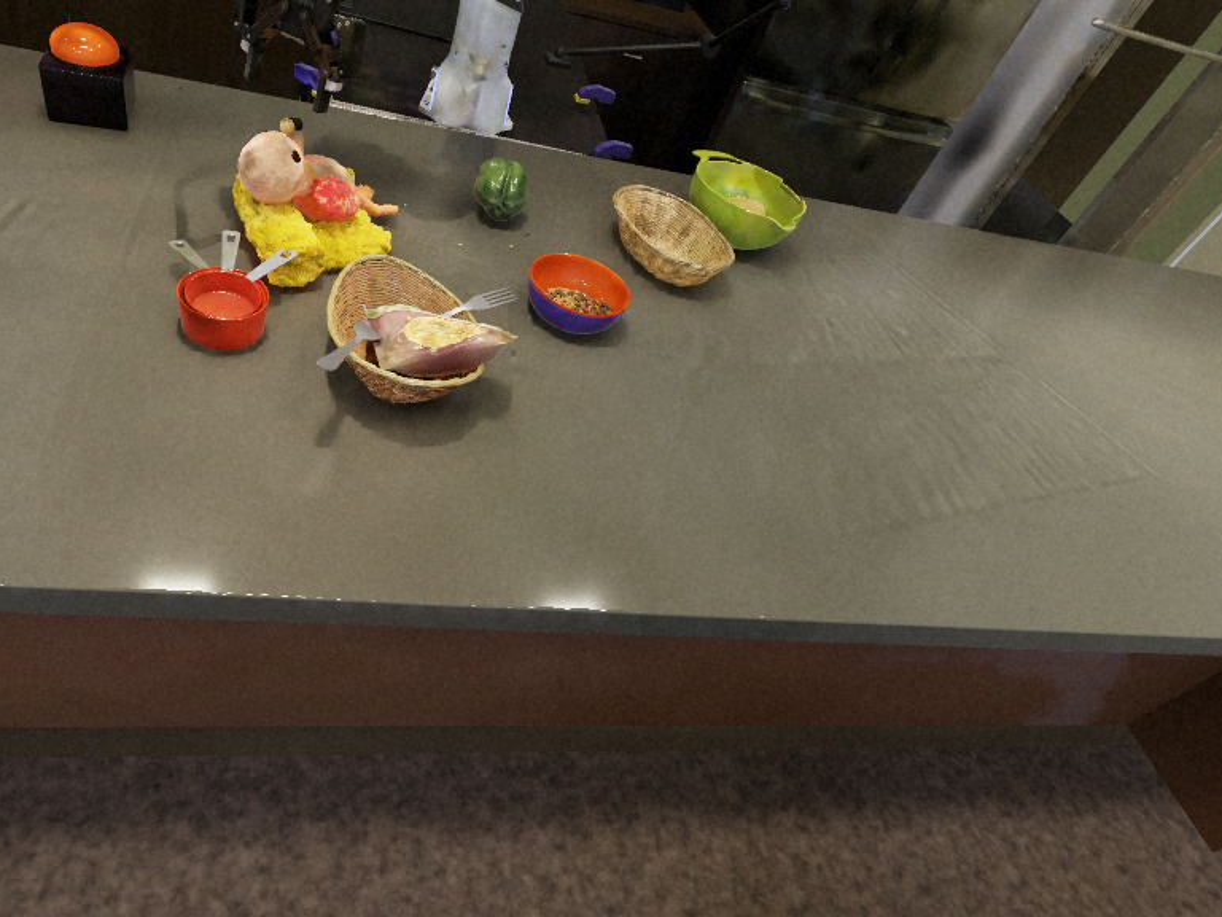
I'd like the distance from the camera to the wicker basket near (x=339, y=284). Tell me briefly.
Depth: 889 mm.
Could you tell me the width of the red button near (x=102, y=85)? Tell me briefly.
That'd be about 130 mm.
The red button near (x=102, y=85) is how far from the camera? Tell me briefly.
1061 mm or so.
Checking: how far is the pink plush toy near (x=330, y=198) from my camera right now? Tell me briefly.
About 975 mm from the camera.
